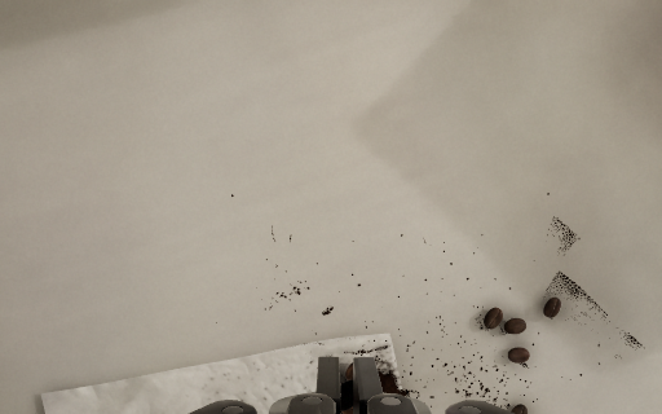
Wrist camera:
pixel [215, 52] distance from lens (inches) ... 12
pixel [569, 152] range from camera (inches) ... 12
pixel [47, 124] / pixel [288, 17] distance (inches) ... 5
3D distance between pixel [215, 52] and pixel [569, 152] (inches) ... 7
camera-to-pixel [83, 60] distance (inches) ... 12
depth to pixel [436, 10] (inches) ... 11
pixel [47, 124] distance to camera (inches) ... 12
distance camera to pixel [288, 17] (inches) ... 11
